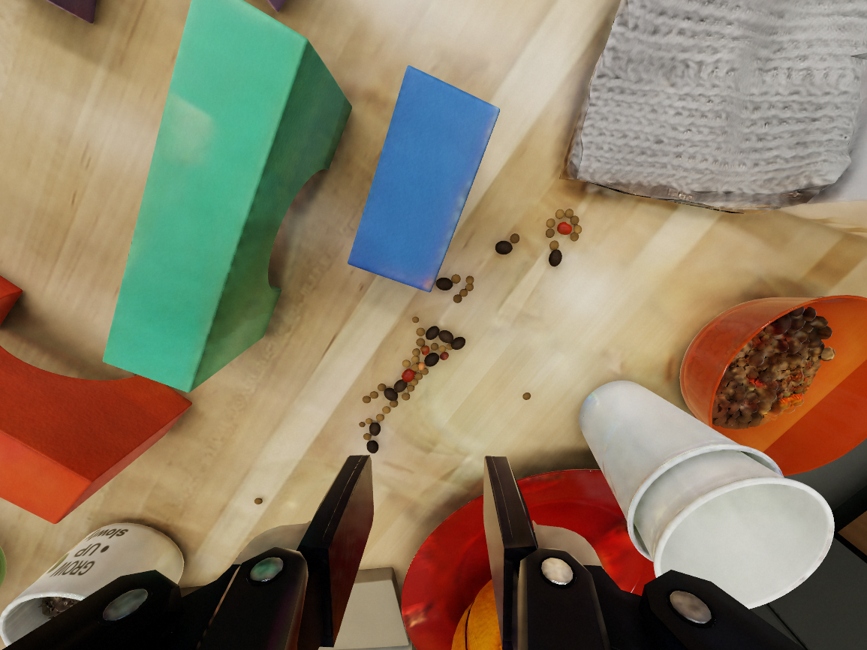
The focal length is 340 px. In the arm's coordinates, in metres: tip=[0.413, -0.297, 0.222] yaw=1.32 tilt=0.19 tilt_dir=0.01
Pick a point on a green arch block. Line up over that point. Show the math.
Green arch block: pixel (172, 307)
Going straight down, the gripper lands at: (427, 337)
Gap right in the image: about -0.105 m
Gap up in the image: about 0.041 m
Image right, in the arm's axes = (cos(yaw), sin(yaw)) = (cos(1.32), sin(1.32)) = (0.248, 0.969)
Image up, in the arm's axes = (-sin(yaw), cos(yaw)) = (-0.969, 0.248)
Move = gap right * image right + gap up * image up = -0.105 * (0.248, 0.969) + 0.041 * (-0.969, 0.248) = (-0.066, -0.092) m
Target = tip + move = (0.413, -0.297) + (-0.066, -0.092) = (0.347, -0.389) m
Length of the move = sqrt((-0.066)^2 + (-0.092)^2) = 0.113 m
Lined up to begin with (within 0.02 m)? 0.113 >= 0.02, so no
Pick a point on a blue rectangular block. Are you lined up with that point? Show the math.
Blue rectangular block: pixel (419, 131)
Going straight down, the gripper lands at: (427, 337)
Gap right in the image: about -0.001 m
Gap up in the image: about 0.107 m
Image right, in the arm's axes = (cos(yaw), sin(yaw)) = (cos(1.32), sin(1.32)) = (0.248, 0.969)
Image up, in the arm's axes = (-sin(yaw), cos(yaw)) = (-0.969, 0.248)
Move = gap right * image right + gap up * image up = -0.001 * (0.248, 0.969) + 0.107 * (-0.969, 0.248) = (-0.104, 0.026) m
Target = tip + move = (0.413, -0.297) + (-0.104, 0.026) = (0.309, -0.271) m
Length of the move = sqrt((-0.104)^2 + 0.026^2) = 0.107 m
Lined up (within 0.02 m)? 0.107 >= 0.02, so no
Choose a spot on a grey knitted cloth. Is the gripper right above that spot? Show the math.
Grey knitted cloth: pixel (737, 65)
Going straight down, the gripper lands at: (427, 337)
Gap right in the image: about 0.155 m
Gap up in the image: about 0.148 m
Image right, in the arm's axes = (cos(yaw), sin(yaw)) = (cos(1.32), sin(1.32)) = (0.248, 0.969)
Image up, in the arm's axes = (-sin(yaw), cos(yaw)) = (-0.969, 0.248)
Move = gap right * image right + gap up * image up = 0.155 * (0.248, 0.969) + 0.148 * (-0.969, 0.248) = (-0.105, 0.187) m
Target = tip + move = (0.413, -0.297) + (-0.105, 0.187) = (0.308, -0.110) m
Length of the move = sqrt((-0.105)^2 + 0.187^2) = 0.214 m
Lined up (within 0.02 m)? 0.214 >= 0.02, so no
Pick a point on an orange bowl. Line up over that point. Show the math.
Orange bowl: pixel (796, 438)
Going straight down, the gripper lands at: (427, 337)
Gap right in the image: about 0.252 m
Gap up in the image: about -0.068 m
Image right, in the arm's axes = (cos(yaw), sin(yaw)) = (cos(1.32), sin(1.32)) = (0.248, 0.969)
Image up, in the arm's axes = (-sin(yaw), cos(yaw)) = (-0.969, 0.248)
Move = gap right * image right + gap up * image up = 0.252 * (0.248, 0.969) + (-0.068) * (-0.969, 0.248) = (0.128, 0.227) m
Target = tip + move = (0.413, -0.297) + (0.128, 0.227) = (0.541, -0.070) m
Length of the move = sqrt(0.128^2 + 0.227^2) = 0.261 m
Lined up to begin with (within 0.02 m)? 0.261 >= 0.02, so no
